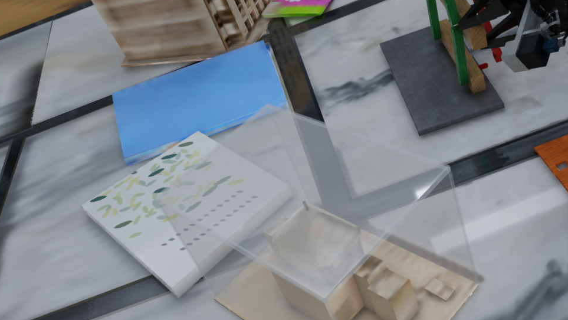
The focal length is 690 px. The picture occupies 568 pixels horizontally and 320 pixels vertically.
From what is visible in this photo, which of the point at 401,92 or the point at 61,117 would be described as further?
the point at 61,117

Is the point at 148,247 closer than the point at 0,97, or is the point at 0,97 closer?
the point at 148,247

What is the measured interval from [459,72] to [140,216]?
521 mm

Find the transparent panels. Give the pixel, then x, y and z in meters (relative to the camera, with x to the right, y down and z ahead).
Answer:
(303, 221), at (0.019, 0.060, 0.675)

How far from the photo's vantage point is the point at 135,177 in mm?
1132

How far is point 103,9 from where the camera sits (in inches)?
55.86

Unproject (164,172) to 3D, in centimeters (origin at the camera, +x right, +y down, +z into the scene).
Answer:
(-19.2, 1.9, 111.7)

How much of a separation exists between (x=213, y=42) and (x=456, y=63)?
0.56 meters

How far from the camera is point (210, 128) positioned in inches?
46.83

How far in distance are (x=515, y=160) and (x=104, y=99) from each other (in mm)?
867

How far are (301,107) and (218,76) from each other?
21.8 cm

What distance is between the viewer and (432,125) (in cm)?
99.7

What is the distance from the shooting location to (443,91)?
3.447ft

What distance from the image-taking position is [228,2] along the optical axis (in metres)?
1.35

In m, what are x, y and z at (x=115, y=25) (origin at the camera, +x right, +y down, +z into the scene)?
(-0.346, -0.278, 1.439)

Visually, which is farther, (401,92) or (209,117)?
(209,117)

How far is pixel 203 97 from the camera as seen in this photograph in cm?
127.1

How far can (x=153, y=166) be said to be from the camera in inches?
44.86
